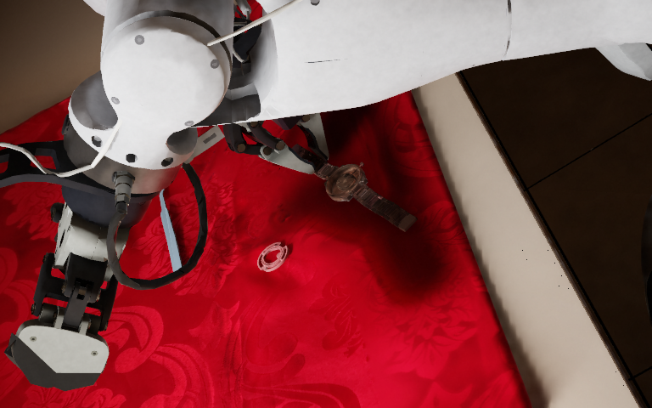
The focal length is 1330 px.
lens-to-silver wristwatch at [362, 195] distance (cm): 113.0
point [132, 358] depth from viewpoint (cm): 116.4
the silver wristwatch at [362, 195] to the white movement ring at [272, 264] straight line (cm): 9.7
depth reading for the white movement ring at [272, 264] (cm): 113.7
